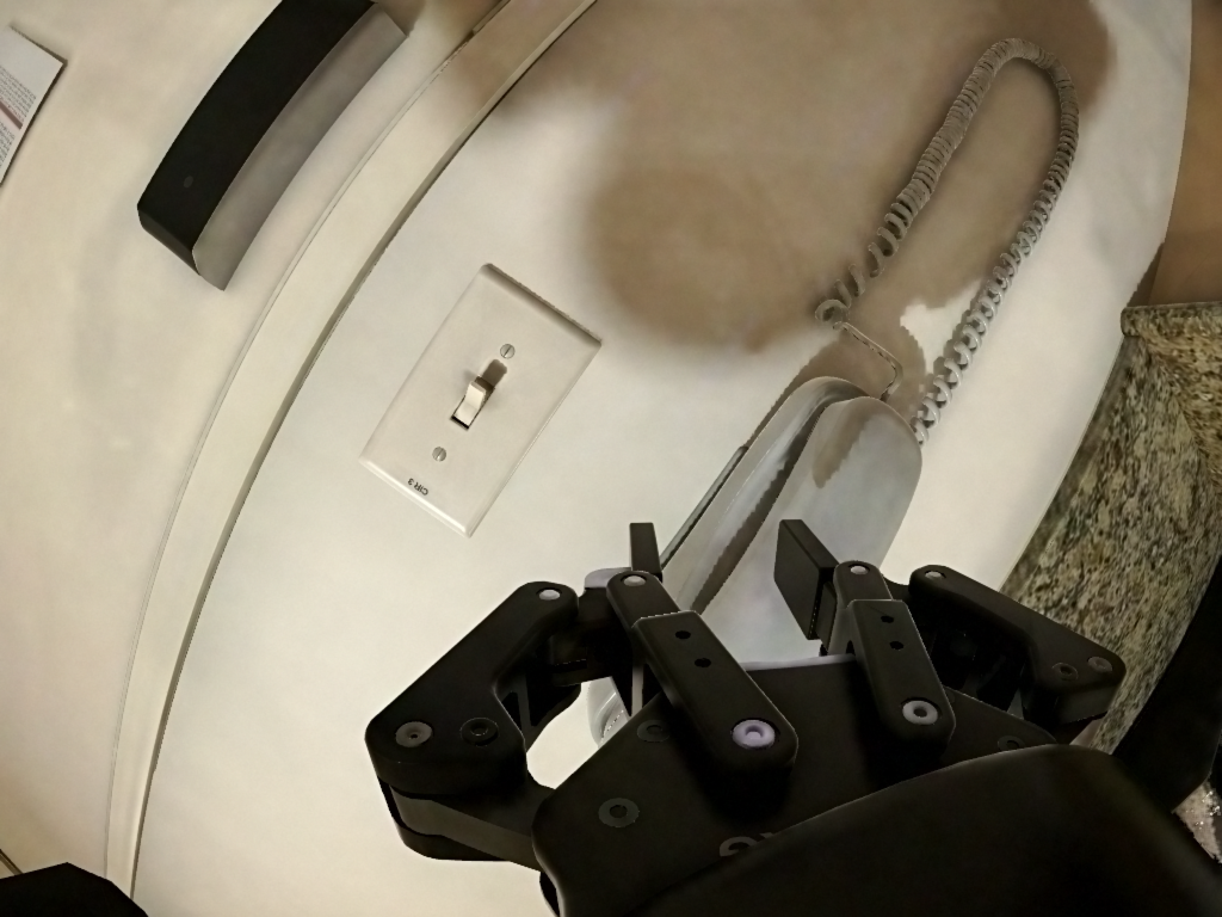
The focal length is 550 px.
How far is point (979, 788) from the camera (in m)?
0.030
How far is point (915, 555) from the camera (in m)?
0.284
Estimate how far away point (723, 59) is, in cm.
24.1
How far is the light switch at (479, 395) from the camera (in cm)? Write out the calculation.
Physical size: about 11.5 cm
Edges: (409, 498), (544, 302)
Size in pixels = sqrt((544 - 409)^2 + (498 - 302)^2) = 238 px
Depth = focal length * physical size / size in pixels = 550 * 11.5 / 238 = 26.6 cm
